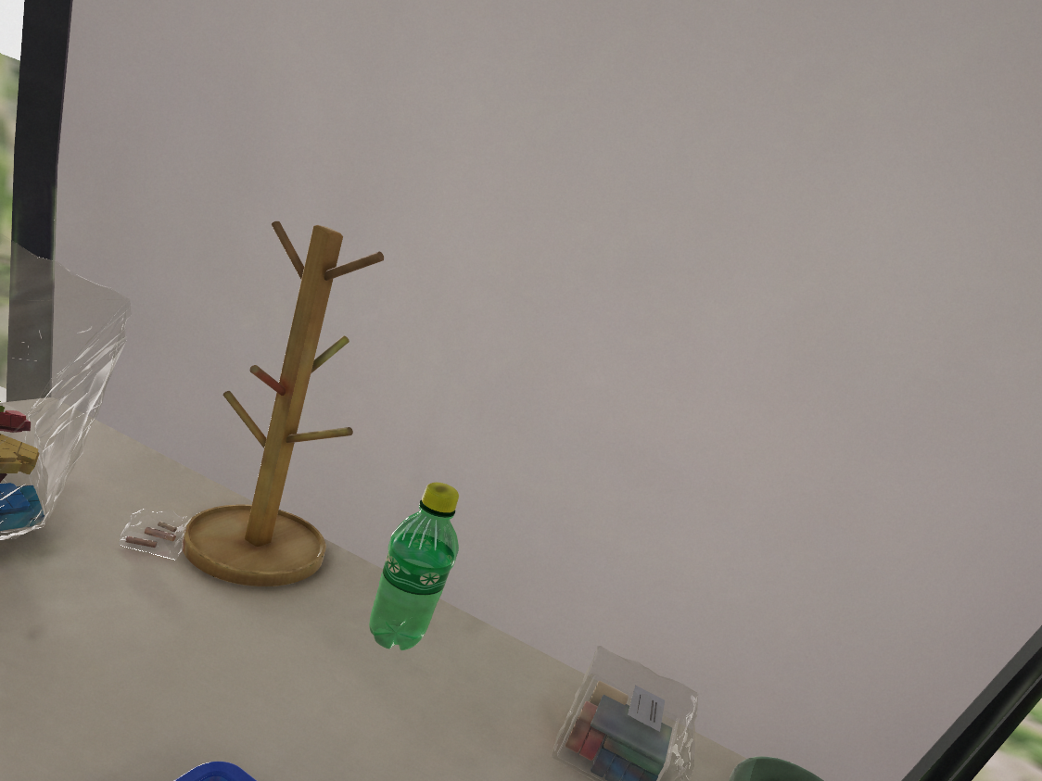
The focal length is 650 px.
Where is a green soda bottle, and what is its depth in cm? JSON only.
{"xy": [407, 590], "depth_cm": 57.6}
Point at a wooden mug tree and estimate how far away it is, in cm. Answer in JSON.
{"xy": [274, 541], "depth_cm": 67.2}
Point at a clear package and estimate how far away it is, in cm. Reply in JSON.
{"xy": [631, 736], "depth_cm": 54.7}
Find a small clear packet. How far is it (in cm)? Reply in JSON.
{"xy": [169, 526], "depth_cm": 62.1}
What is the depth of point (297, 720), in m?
0.500
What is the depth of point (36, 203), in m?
1.025
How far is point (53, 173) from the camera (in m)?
1.003
